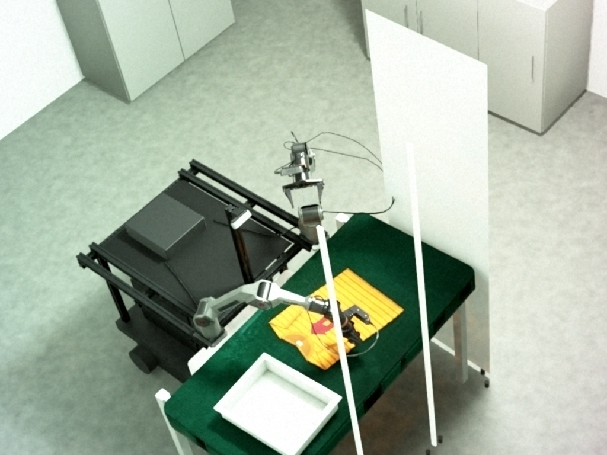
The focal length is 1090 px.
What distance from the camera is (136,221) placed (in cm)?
465.1

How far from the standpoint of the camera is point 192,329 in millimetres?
4271

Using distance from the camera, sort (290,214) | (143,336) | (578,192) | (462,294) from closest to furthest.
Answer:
1. (462,294)
2. (290,214)
3. (143,336)
4. (578,192)

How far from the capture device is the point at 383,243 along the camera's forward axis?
4496 mm

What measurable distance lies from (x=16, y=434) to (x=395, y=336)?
193.9cm

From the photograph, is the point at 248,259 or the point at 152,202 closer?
the point at 248,259

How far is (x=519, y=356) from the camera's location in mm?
4925

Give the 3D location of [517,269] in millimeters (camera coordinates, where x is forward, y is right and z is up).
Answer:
(5261, 1032, -205)

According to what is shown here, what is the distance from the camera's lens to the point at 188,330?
427.0cm

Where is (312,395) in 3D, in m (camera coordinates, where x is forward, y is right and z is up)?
(4.031, 0.034, -0.622)

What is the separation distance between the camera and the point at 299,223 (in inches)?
175.09

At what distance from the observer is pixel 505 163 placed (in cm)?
575.1

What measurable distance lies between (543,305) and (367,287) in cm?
115.9

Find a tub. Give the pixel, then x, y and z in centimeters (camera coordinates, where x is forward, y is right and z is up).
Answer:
(287,403), at (402.1, -6.0, -65.1)

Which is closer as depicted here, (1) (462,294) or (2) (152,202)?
(1) (462,294)

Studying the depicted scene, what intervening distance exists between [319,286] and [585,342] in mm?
1358

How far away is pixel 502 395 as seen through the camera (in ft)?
15.742

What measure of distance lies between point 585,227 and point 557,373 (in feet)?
2.925
